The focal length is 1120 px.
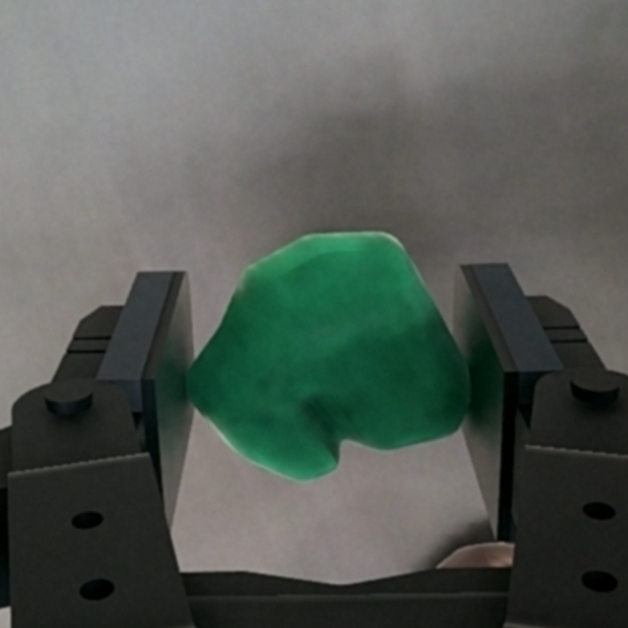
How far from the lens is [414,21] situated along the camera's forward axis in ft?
0.63

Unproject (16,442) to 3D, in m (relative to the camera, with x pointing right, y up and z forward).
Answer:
(-0.029, -0.013, 0.109)

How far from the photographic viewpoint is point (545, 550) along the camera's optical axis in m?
0.08

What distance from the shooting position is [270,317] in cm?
14.4

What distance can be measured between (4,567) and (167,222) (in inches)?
4.01

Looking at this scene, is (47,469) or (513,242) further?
(513,242)

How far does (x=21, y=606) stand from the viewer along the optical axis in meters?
0.08

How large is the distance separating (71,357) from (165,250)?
2.86 inches

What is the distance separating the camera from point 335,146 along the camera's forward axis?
0.20m

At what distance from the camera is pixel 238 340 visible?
147mm

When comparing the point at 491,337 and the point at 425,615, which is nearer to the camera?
the point at 425,615

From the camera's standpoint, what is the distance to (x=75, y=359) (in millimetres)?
138

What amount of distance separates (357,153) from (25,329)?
0.236ft

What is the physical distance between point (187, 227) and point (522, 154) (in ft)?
0.20

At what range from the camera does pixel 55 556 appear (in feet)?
0.27

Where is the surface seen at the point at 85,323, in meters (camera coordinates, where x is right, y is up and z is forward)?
(-0.030, -0.001, 0.148)

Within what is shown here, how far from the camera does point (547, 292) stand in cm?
21.4

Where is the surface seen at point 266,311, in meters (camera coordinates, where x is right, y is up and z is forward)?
(-0.006, 0.000, 0.145)

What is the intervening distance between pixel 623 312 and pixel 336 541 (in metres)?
0.07

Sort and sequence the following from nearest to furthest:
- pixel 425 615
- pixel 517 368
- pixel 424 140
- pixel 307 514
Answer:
pixel 425 615 < pixel 517 368 < pixel 424 140 < pixel 307 514

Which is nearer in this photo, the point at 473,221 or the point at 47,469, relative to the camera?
the point at 47,469

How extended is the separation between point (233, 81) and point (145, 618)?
0.442 feet

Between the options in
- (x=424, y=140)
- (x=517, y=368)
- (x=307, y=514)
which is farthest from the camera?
(x=307, y=514)
